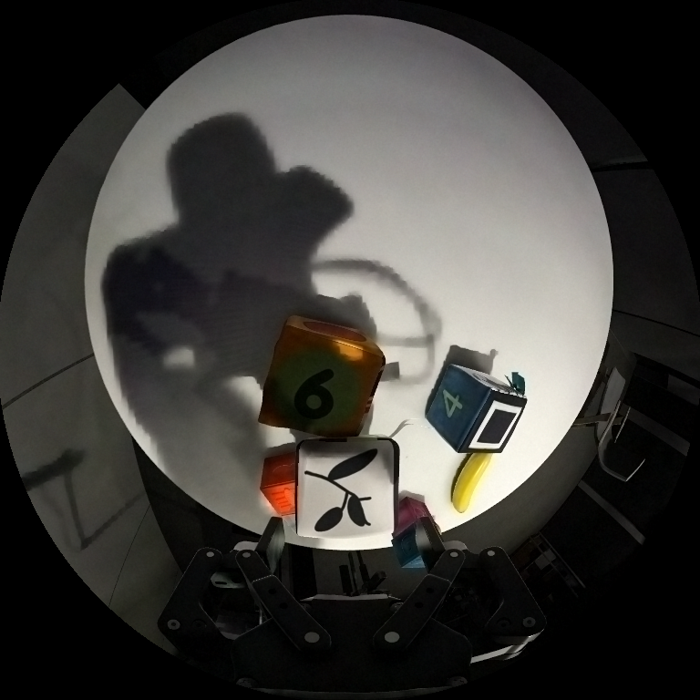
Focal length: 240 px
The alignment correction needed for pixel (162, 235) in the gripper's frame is 19.3 cm to the left and 23.5 cm up.
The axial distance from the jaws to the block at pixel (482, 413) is 6.9 cm.
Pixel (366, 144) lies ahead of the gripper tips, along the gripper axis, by 3.7 cm.
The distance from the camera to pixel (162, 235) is 17.9 cm.
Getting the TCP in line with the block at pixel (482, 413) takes 13.0 cm to the right and 5.7 cm up.
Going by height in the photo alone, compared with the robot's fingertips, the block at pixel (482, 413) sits higher.
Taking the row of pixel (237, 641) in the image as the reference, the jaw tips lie above it.
